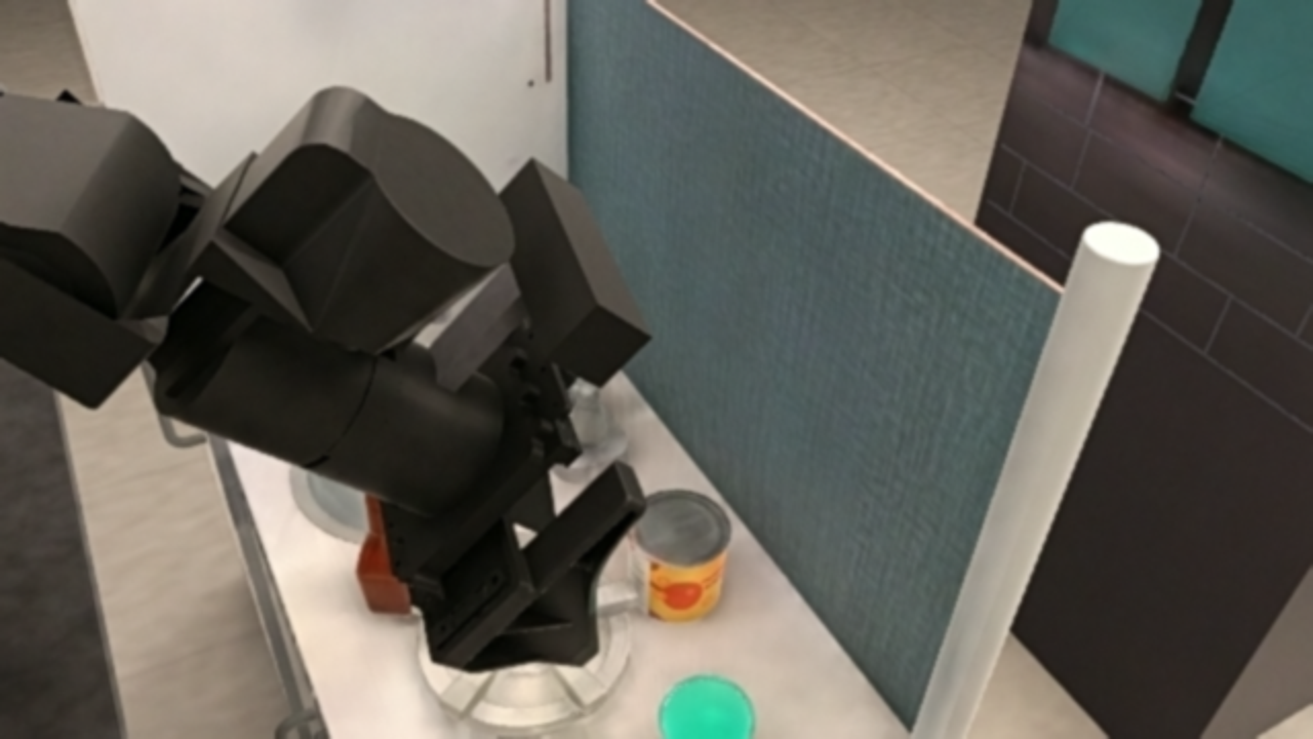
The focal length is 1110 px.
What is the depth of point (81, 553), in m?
0.566
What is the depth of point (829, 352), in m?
0.596
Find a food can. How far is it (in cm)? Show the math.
Position in the image: (667, 579)
Endpoints: (662, 621), (687, 490)
Size in pixels = sqrt((687 - 662)^2 + (621 - 490)^2) = 133 px
True size: about 8.2 cm
Depth = focal length * true size / size in pixels = 1110 * 8.2 / 133 = 68.4 cm
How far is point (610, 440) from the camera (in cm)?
79.2
